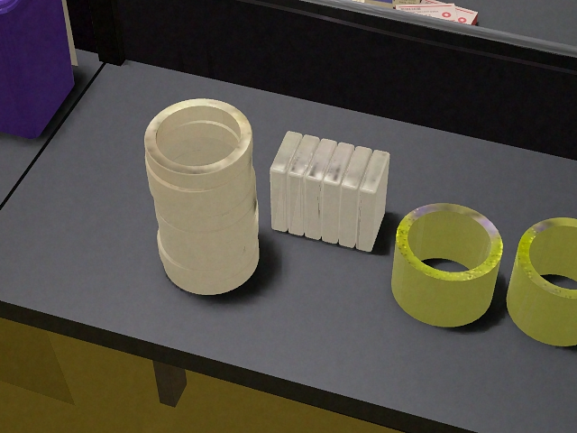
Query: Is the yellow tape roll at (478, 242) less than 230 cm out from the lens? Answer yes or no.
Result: Yes
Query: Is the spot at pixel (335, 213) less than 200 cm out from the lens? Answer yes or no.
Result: Yes
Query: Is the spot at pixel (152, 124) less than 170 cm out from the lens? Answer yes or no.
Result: Yes
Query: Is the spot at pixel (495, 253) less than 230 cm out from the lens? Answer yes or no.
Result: Yes
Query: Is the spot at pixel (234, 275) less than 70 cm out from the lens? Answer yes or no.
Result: No
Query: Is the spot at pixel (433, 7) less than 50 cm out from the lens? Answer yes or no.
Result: No
